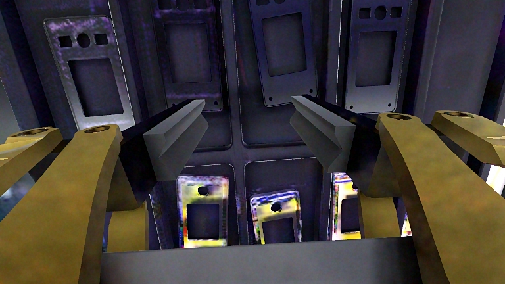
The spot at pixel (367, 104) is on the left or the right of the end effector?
right
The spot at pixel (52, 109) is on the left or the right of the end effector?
left
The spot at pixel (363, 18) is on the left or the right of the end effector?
right
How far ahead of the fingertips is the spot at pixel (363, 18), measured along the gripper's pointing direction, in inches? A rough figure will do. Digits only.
2
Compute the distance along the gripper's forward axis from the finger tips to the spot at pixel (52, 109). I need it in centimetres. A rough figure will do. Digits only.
3
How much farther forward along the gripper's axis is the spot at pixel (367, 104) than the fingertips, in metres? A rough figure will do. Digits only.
0.03
